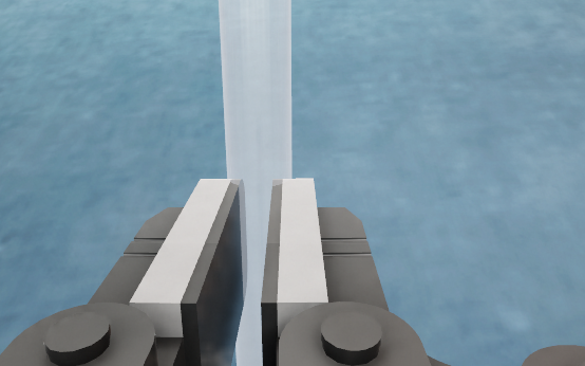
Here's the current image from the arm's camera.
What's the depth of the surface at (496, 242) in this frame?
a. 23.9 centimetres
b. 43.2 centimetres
a
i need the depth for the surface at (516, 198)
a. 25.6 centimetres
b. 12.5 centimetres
a
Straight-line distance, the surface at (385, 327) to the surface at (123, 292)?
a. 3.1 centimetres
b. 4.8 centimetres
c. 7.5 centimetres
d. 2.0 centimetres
a
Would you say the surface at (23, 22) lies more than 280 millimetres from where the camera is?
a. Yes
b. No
a
